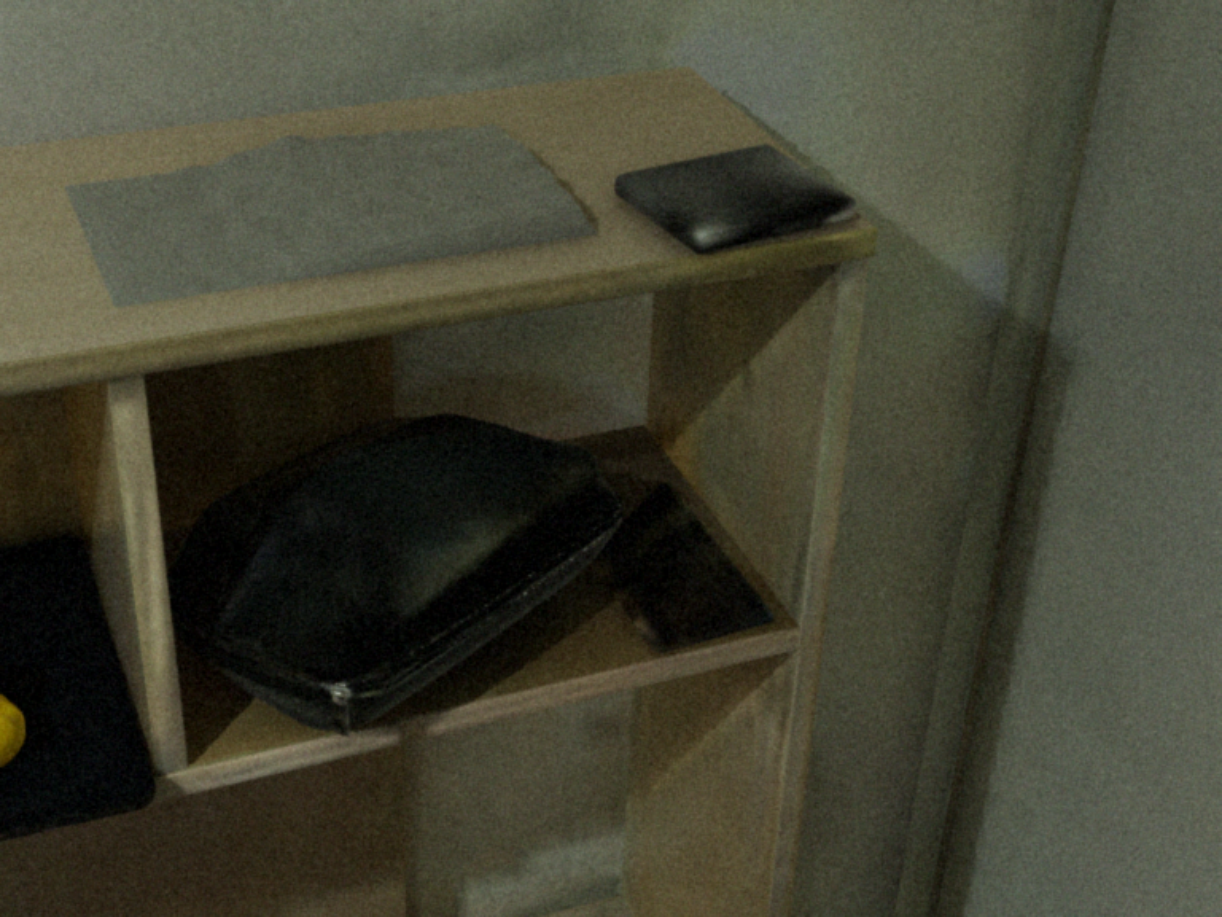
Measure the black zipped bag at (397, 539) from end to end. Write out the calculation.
True size ≈ 23.4 cm
Edge pixels: (213, 665), (546, 439)
Size in pixels = √((546 - 213)² + (665 - 439)²) = 402 px
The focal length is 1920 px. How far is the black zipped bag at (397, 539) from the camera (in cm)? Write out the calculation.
Depth = focal length · true size / size in pixels = 1920 · 23.4 / 402 = 111.8 cm
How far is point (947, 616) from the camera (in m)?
1.67
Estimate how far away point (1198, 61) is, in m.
1.30
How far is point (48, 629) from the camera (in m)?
1.14
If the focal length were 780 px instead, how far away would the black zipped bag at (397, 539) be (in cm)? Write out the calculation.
Depth = focal length · true size / size in pixels = 780 · 23.4 / 402 = 45.4 cm
